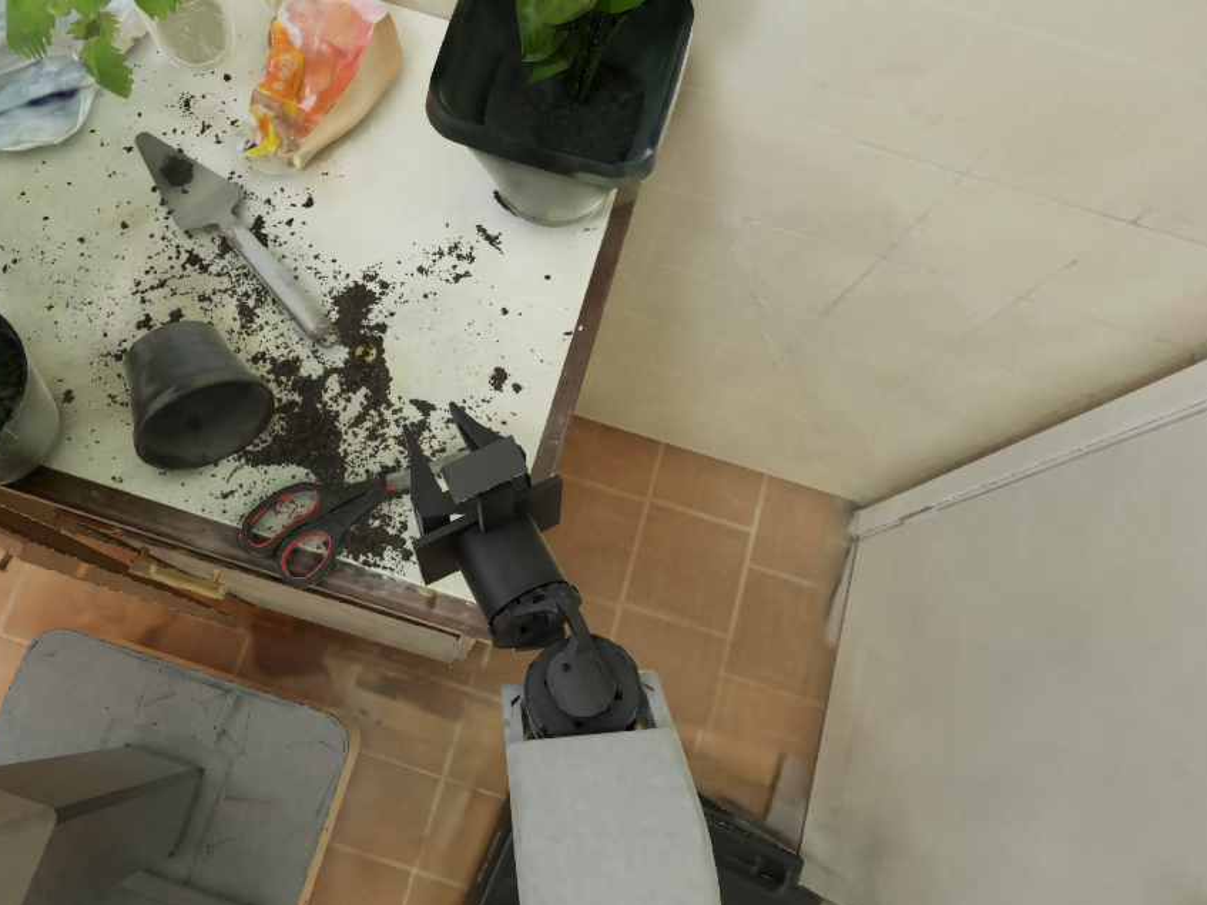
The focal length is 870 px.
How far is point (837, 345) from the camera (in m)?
1.137
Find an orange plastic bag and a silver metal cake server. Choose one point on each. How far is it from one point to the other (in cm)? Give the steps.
Orange plastic bag: at (295, 91), depth ≈ 69.3 cm
Silver metal cake server: at (217, 194), depth ≈ 73.7 cm
Difference in the image plane ≈ 10.3 cm
Depth difference = 73.7 - 69.3 = 4.4 cm
Straight-line distance = √(difference in the image plane² + depth difference²) = √(10.3² + 4.4²) = 11.2 cm
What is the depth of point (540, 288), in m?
0.733
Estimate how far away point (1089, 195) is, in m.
0.766
